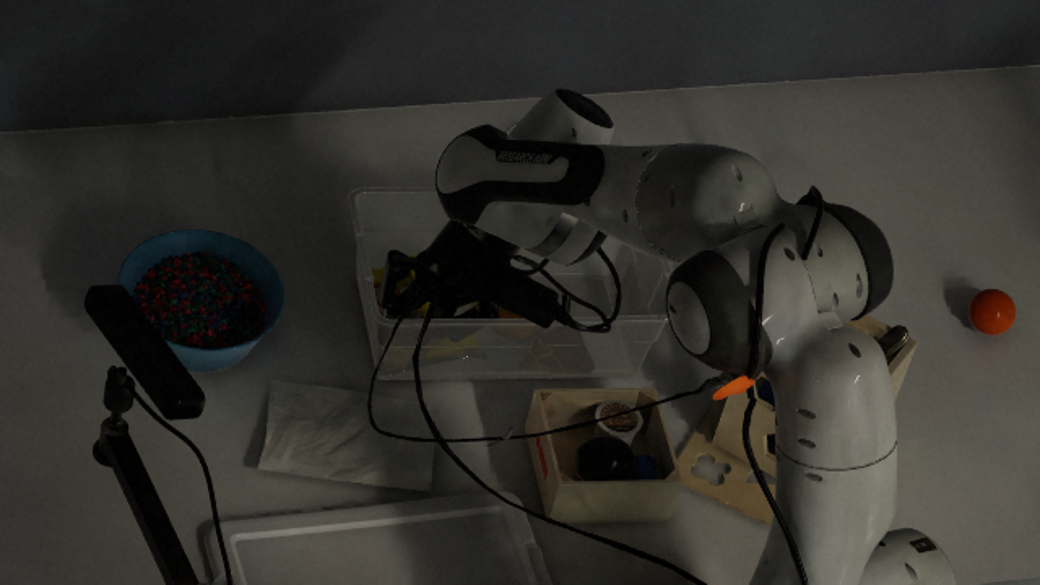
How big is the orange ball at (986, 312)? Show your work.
True size ≈ 5.2 cm
Edges: (968, 312), (1015, 312)
Apparent size = 1015 - 968 = 47 px
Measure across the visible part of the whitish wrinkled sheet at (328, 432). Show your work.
True size ≈ 17.4 cm
Edges: (266, 424), (433, 448)
Apparent size = √((433 - 266)² + (448 - 424)²) = 169 px
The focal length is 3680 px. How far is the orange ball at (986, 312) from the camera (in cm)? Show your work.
Depth = focal length × true size / apparent size = 3680 × 5.2 / 47 = 407.1 cm
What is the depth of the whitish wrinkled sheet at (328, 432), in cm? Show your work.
Depth = focal length × true size / apparent size = 3680 × 17.4 / 169 = 378.9 cm
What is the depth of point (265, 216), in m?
4.023
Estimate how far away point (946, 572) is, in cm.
345.0
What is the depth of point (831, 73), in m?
4.340
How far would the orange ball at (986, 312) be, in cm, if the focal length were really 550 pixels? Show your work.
Depth = focal length × true size / apparent size = 550 × 5.2 / 47 = 60.9 cm
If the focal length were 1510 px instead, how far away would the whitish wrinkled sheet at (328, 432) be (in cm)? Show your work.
Depth = focal length × true size / apparent size = 1510 × 17.4 / 169 = 155.5 cm
